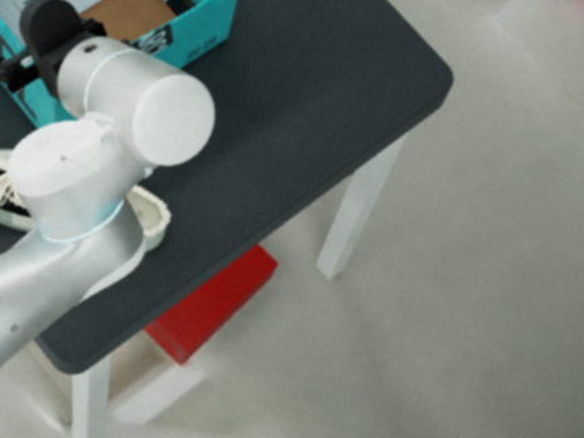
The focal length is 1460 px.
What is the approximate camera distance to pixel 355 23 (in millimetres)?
2070

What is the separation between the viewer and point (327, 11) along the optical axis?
207.1 cm

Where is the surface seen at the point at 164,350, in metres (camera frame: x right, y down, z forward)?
(-0.232, 0.238, 2.647)

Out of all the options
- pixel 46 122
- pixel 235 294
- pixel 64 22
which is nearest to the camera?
pixel 64 22

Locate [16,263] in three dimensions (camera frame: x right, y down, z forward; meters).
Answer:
(-0.289, 0.047, 1.523)

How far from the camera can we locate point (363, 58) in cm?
204.9

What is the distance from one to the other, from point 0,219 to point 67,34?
31.7cm

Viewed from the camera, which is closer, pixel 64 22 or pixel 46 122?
pixel 64 22

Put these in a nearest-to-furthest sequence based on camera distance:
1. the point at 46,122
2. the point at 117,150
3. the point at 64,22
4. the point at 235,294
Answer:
the point at 117,150, the point at 64,22, the point at 46,122, the point at 235,294

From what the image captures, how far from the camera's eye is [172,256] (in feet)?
6.218

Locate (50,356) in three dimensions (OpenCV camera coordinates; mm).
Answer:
(-309, 176, 1856)

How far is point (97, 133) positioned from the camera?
1.498 meters

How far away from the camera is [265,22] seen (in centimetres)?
205.1

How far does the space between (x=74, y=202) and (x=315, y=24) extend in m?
0.661

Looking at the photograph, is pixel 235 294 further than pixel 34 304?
Yes

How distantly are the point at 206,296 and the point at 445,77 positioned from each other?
0.783 m

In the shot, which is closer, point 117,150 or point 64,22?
point 117,150

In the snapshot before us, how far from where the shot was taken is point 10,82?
66.13 inches

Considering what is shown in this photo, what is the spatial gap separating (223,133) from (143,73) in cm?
48.6

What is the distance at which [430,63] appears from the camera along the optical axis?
6.760ft

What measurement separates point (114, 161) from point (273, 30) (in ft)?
1.974

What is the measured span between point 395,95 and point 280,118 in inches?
6.58

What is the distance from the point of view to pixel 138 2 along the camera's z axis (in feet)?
6.665
